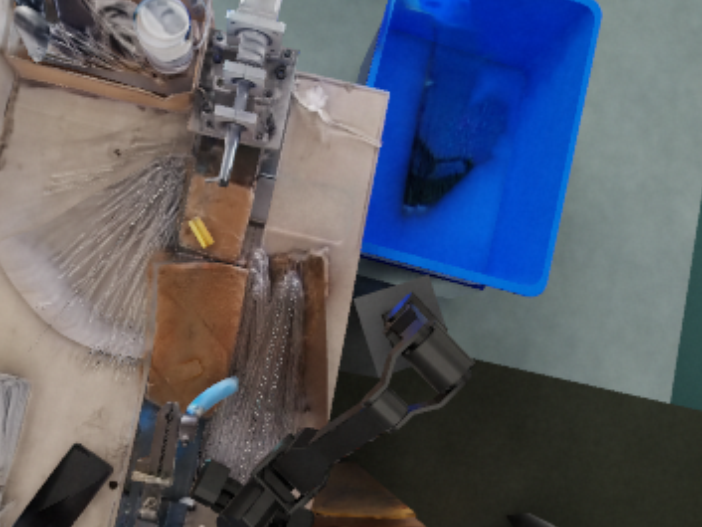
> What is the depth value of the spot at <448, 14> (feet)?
approx. 5.4 feet
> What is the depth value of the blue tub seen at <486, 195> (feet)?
approx. 5.6 feet
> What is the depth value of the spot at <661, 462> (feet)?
approx. 6.6 feet
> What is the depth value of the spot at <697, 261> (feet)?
approx. 6.9 feet
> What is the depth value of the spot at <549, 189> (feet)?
approx. 4.9 feet
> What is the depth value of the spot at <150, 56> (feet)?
approx. 3.6 feet
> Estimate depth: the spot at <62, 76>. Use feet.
approx. 3.7 feet
